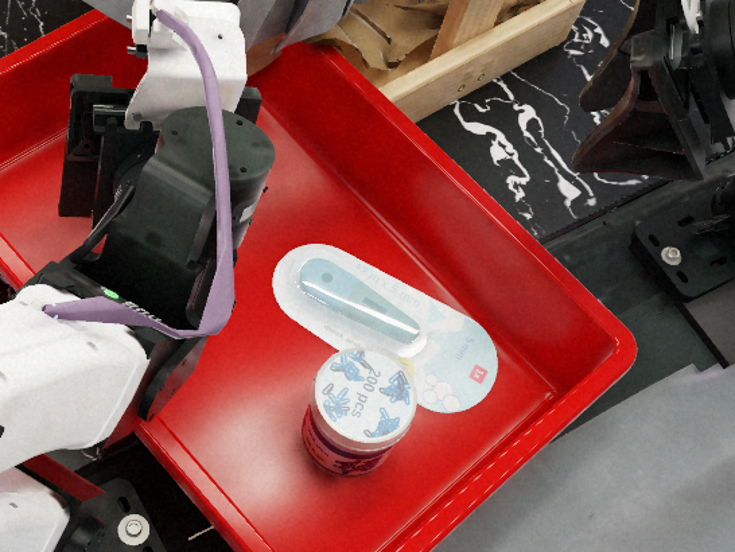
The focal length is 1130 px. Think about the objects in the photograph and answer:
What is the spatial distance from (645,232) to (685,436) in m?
0.159

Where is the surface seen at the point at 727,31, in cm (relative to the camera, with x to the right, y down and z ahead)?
(19.3, -13.1, 61.9)

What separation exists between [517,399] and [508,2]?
0.324 m

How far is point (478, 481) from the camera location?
68.2 cm

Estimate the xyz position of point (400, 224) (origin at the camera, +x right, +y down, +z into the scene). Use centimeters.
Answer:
(2.4, -3.9, 84.5)

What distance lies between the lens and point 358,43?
0.845 metres

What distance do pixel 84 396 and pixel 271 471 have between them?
0.948ft

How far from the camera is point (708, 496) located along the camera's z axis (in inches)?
31.46

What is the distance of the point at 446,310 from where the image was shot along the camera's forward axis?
82.3 cm

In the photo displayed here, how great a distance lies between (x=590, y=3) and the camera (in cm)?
101.6

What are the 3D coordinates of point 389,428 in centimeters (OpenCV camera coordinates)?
(1.3, 9.3, 69.2)

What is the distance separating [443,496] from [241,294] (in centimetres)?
19.7

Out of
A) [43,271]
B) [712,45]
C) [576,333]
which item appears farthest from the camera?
[576,333]

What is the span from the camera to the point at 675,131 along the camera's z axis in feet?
2.097

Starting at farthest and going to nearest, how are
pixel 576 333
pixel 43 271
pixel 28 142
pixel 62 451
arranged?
pixel 28 142 > pixel 576 333 > pixel 62 451 > pixel 43 271

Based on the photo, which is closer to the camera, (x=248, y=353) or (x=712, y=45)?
(x=712, y=45)

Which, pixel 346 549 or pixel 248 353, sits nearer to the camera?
pixel 346 549

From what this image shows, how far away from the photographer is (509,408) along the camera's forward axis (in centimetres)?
79.7

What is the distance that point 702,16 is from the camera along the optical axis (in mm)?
604

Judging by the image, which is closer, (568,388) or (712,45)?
(712,45)

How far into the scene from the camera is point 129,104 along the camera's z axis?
0.620m

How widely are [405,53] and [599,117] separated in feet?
0.593

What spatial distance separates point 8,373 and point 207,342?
0.388m
